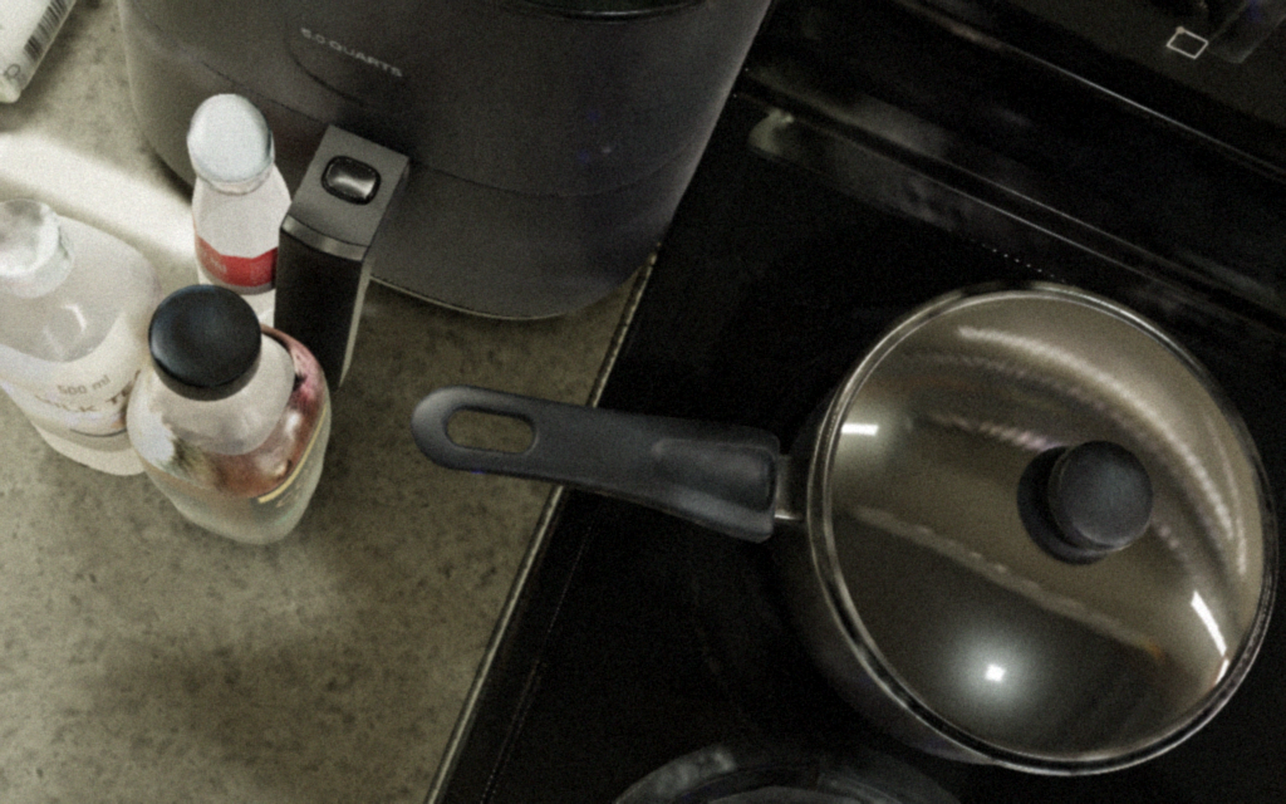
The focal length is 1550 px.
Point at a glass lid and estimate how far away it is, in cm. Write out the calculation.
Pixel: (1044, 613)
Opposite edges: (929, 300), (1156, 756)
Size in pixels = √((1156 - 929)² + (756 - 300)²) = 509 px
Actual size ≈ 19.5 cm
Distance from the camera = focal length · actual size / size in pixels = 1550 · 19.5 / 509 = 59.4 cm
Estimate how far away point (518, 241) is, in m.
0.638
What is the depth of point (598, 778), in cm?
64.5
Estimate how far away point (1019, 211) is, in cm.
73.9
